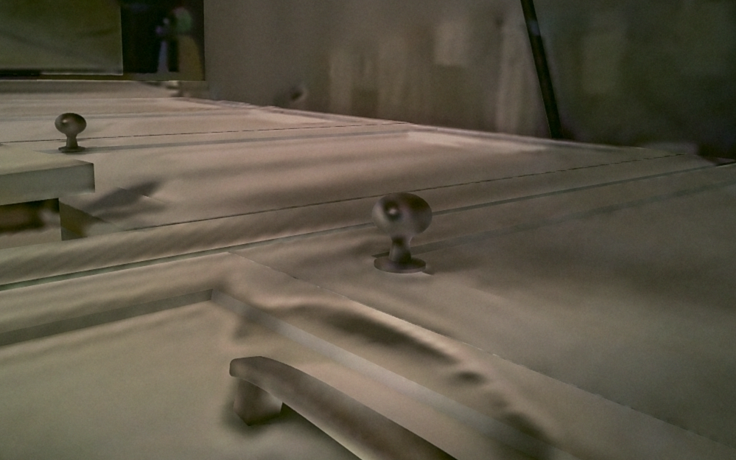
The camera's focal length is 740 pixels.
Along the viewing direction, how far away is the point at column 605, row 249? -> Roughly 44.7 centimeters
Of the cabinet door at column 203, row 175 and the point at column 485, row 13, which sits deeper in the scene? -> The point at column 485, row 13
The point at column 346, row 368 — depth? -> Roughly 26.3 centimeters
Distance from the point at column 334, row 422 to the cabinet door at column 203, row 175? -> Roughly 51.4 centimeters
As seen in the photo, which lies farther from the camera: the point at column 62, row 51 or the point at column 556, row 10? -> The point at column 62, row 51
